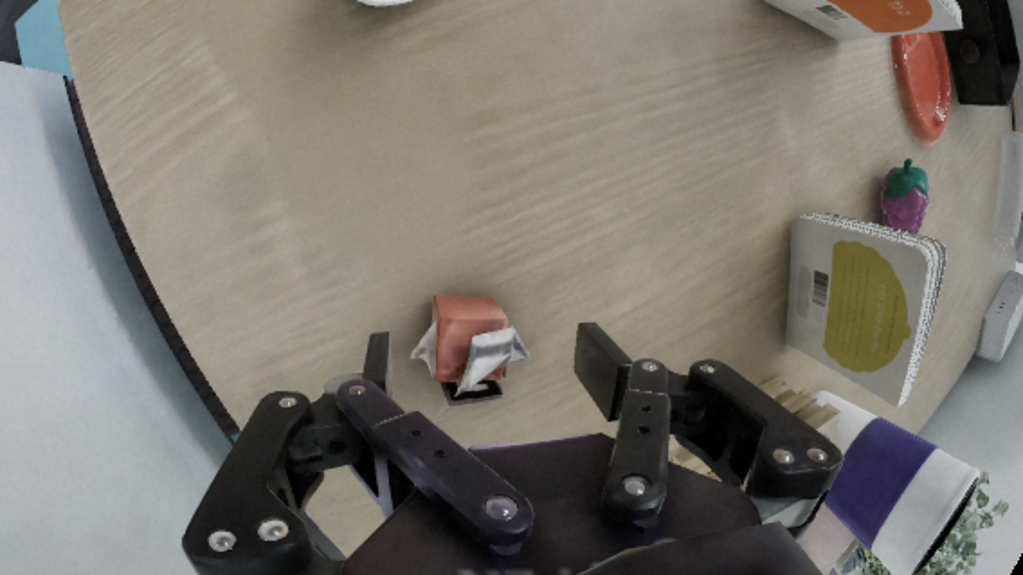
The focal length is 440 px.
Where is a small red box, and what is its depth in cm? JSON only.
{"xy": [481, 346], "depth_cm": 16.5}
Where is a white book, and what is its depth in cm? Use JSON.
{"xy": [854, 271], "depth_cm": 17.1}
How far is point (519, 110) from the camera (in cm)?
18.4
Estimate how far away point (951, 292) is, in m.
0.287
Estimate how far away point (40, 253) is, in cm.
17.0
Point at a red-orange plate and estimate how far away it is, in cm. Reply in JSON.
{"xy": [926, 87], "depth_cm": 21.4}
